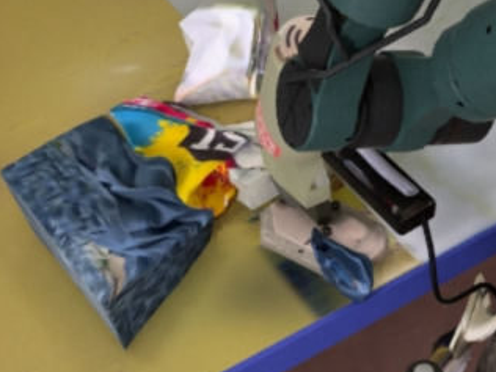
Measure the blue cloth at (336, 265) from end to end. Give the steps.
True size: about 5.9 cm
Edge pixels: (314, 253), (373, 285)
Apparent size = sqrt((373 - 314)^2 + (285 - 253)^2) = 67 px
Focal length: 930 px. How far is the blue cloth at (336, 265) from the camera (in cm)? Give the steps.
Depth = focal length * true size / apparent size = 930 * 5.9 / 67 = 81.9 cm
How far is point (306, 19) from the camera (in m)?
0.735
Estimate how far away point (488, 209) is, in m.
0.879
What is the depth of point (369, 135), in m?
0.587
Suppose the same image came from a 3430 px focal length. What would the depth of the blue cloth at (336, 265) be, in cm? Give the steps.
Depth = focal length * true size / apparent size = 3430 * 5.9 / 67 = 302.0 cm
